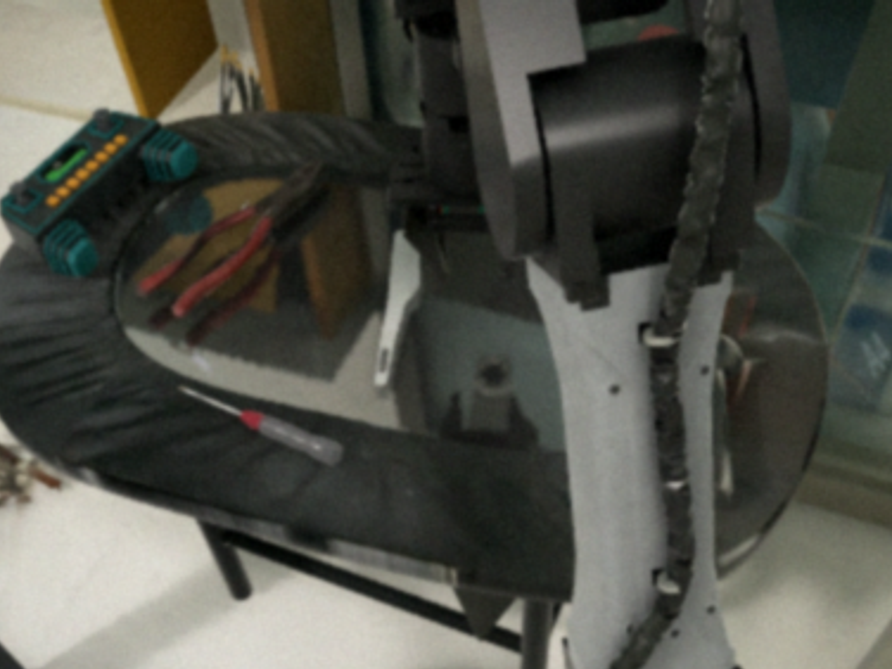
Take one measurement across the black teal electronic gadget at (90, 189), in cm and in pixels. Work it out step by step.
Real size ≈ 16.2 cm
Opposite edges: (27, 251), (160, 121)
Apparent size = √((160 - 27)² + (251 - 121)²) = 186 px
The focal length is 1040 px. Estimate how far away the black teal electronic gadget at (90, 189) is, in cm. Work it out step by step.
Depth = focal length · real size / apparent size = 1040 · 16.2 / 186 = 90.6 cm
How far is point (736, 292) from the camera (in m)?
0.79
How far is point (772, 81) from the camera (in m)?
0.32
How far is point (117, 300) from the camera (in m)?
0.83
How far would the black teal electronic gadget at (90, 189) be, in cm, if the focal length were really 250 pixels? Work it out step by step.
Depth = focal length · real size / apparent size = 250 · 16.2 / 186 = 21.8 cm
